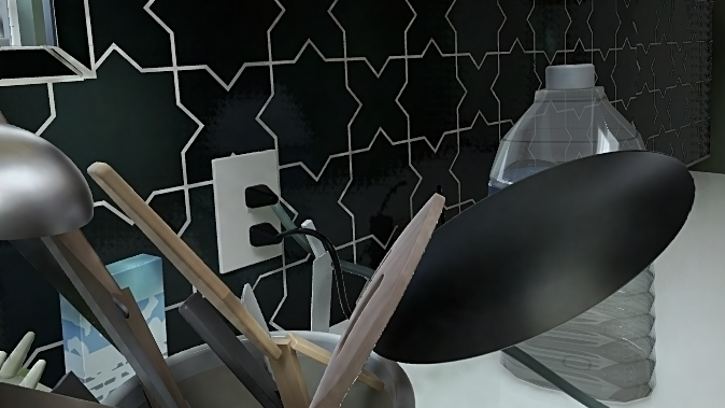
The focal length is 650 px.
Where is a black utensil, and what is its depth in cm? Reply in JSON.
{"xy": [211, 332], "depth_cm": 29.5}
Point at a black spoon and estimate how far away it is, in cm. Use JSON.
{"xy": [608, 228], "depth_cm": 24.3}
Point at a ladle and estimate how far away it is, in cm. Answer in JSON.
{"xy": [50, 198], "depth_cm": 23.7}
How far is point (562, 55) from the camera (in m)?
1.150
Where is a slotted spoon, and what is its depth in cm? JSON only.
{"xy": [370, 331], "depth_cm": 19.6}
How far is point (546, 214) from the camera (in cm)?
25.3
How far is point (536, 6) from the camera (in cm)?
107.3
